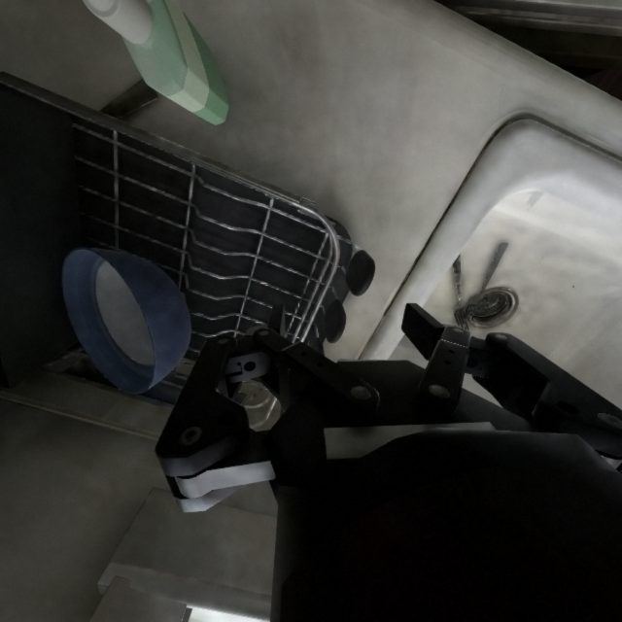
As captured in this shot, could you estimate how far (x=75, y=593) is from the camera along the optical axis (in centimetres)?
25.2

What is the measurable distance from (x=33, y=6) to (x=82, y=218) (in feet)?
0.675

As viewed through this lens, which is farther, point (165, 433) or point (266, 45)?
point (266, 45)

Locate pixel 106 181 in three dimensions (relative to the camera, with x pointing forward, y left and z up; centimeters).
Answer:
(28.7, 25.8, 16.4)

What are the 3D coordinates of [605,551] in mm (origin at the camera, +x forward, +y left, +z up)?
(22, -29, -24)

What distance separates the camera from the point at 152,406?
0.428m

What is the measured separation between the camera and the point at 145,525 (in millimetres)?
302

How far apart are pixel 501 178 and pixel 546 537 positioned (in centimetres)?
35.7

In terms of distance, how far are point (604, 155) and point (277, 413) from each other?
61.0 centimetres

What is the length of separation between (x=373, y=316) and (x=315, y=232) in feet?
0.543

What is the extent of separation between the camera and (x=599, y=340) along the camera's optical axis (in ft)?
1.748

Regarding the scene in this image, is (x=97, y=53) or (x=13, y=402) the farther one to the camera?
(x=13, y=402)

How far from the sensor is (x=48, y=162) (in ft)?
0.741

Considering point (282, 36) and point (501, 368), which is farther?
point (282, 36)

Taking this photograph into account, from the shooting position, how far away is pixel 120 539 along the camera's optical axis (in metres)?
0.285

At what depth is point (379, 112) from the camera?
258 mm

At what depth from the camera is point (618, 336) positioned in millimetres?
508
